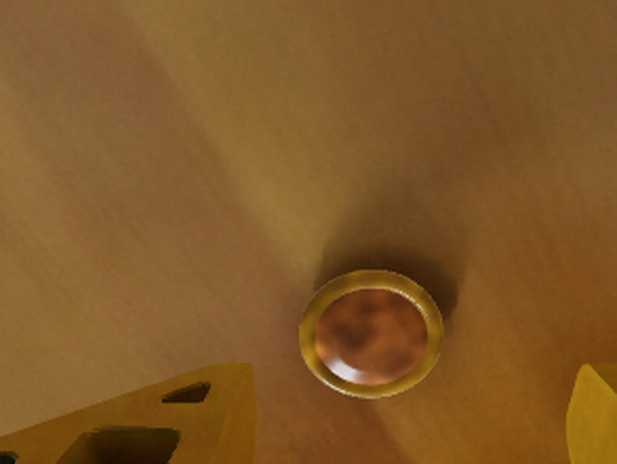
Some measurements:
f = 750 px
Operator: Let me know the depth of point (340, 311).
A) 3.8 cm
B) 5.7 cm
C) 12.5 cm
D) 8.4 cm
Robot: C
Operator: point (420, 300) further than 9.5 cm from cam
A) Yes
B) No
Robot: A
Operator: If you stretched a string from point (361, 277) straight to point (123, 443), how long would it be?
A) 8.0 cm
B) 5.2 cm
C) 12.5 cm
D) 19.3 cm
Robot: B
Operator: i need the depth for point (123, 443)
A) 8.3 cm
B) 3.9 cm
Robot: A
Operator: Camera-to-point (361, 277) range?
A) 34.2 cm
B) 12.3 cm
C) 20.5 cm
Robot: B
